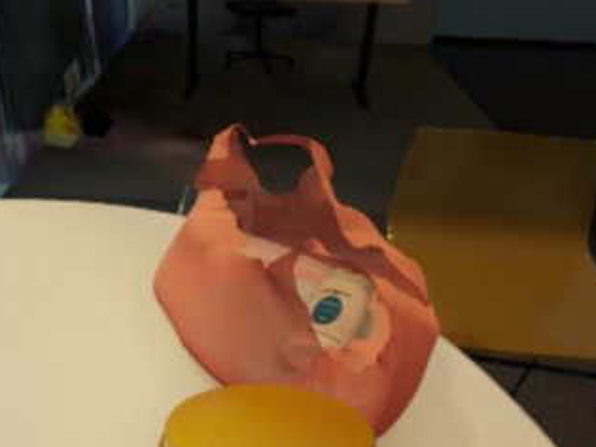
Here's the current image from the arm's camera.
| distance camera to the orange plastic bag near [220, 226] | 438 mm. |
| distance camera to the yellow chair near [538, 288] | 1273 mm. |
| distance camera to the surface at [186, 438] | 102 mm. |
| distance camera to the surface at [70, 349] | 459 mm. |
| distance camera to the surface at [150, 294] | 536 mm. |
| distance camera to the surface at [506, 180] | 1373 mm. |
